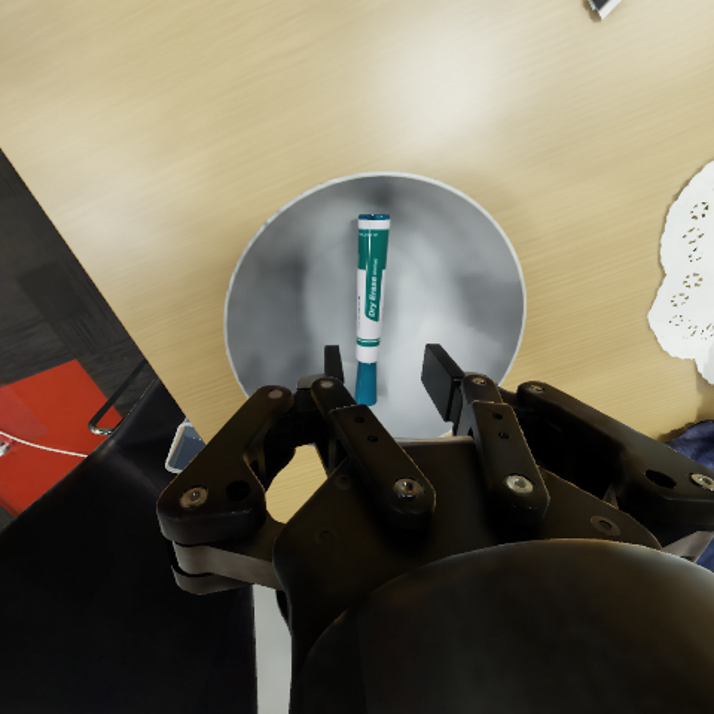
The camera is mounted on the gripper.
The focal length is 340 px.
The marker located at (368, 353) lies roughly 2.4 inches from the fingertips.
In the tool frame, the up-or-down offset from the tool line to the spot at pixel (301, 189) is 3.1 inches up.
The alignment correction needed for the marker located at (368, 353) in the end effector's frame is 0.1 inches right and 0.9 inches down.
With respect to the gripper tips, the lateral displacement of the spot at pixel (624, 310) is 8.0 inches right.
